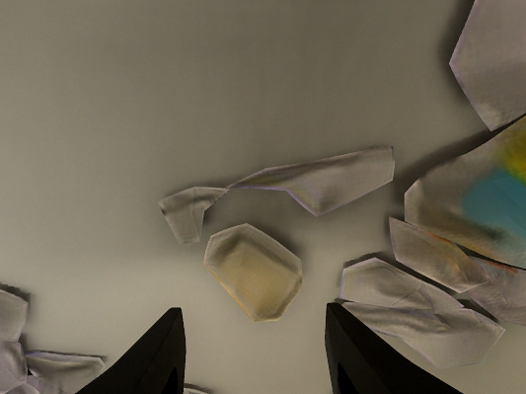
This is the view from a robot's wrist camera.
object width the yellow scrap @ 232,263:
33 millimeters.
